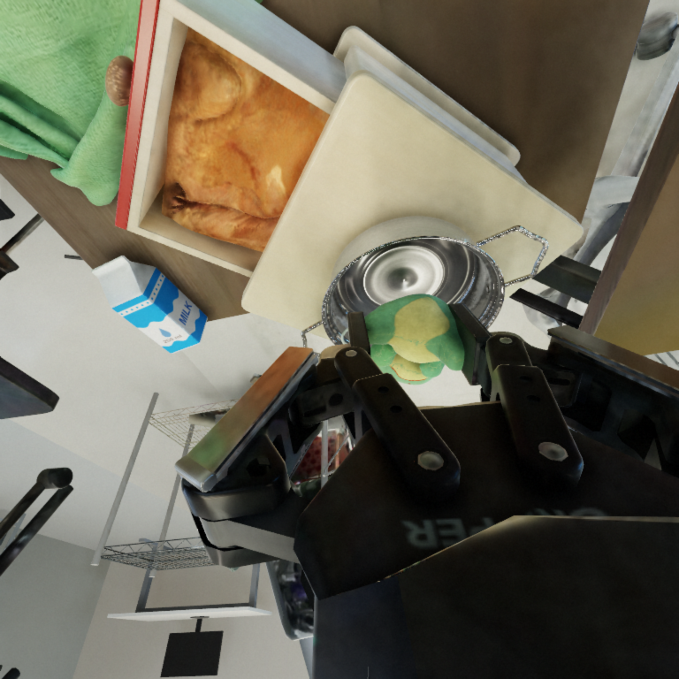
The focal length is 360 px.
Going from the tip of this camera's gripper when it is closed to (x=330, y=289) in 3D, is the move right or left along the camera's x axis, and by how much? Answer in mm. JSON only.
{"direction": "left", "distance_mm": 36}

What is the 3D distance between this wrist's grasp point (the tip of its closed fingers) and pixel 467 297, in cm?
7.7

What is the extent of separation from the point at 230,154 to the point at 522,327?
4.992 ft

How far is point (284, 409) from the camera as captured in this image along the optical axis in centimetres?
10.6

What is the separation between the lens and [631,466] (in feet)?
0.26

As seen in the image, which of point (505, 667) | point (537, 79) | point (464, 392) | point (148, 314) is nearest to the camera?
point (505, 667)

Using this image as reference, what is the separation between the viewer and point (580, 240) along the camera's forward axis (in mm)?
1165

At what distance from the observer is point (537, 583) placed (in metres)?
0.04

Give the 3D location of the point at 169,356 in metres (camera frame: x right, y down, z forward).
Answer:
(-0.754, 0.076, 1.597)

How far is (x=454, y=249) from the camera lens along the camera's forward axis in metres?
0.20

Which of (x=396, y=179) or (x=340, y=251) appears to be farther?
(x=340, y=251)

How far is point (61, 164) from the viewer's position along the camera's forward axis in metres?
0.25

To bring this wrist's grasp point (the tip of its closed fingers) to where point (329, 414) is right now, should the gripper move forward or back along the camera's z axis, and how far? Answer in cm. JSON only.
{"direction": "back", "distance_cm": 4.6}

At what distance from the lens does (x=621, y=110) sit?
883mm

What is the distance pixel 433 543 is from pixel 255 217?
213 mm

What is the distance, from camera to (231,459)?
8.4cm

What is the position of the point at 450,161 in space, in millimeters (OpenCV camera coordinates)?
(51, -83, 167)

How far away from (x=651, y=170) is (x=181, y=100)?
22.5 cm

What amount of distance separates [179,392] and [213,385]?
204mm

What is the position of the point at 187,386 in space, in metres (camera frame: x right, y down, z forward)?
(-0.750, 0.234, 1.783)

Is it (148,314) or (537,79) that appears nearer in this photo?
(537,79)

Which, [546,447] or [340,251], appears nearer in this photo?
[546,447]

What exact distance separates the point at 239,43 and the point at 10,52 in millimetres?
163

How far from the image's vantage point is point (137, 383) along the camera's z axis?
175.2 centimetres

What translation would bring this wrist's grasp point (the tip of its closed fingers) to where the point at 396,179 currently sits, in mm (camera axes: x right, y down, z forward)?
(-4, -70, 0)

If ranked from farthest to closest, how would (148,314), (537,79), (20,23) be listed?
(148,314) > (537,79) > (20,23)

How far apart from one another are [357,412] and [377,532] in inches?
1.66
